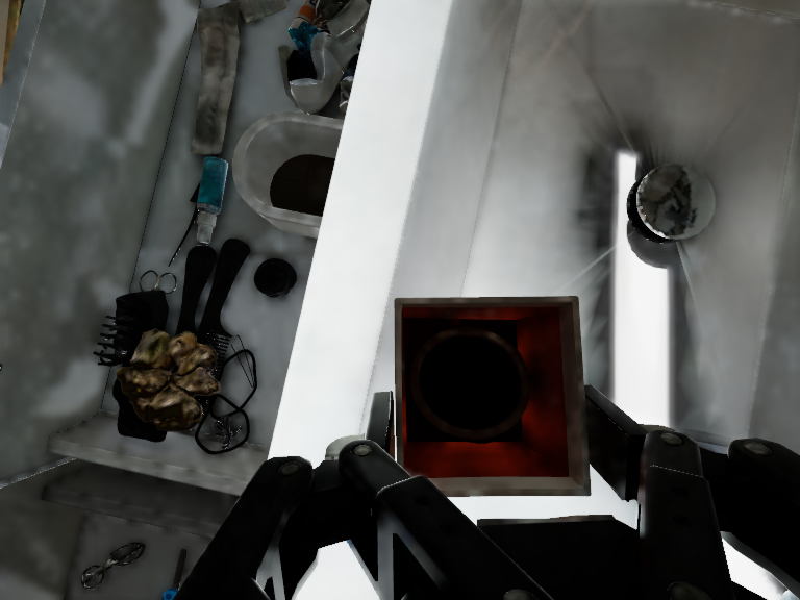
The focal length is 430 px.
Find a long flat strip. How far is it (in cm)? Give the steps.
Location: (210, 118)
Endpoints: (212, 154), (219, 5)
Size in pixels = √((219 − 212)² + (154 − 5)²) = 149 px
True size ≈ 18.4 cm
Distance = focal length × true size ÷ size in pixels = 430 × 18.4 ÷ 149 = 53.1 cm
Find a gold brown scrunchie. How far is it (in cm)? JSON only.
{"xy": [170, 399], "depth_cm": 46.0}
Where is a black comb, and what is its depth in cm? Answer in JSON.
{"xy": [193, 275], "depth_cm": 51.8}
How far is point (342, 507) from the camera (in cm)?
10.8
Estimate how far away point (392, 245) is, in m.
0.259
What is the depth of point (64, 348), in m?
0.448
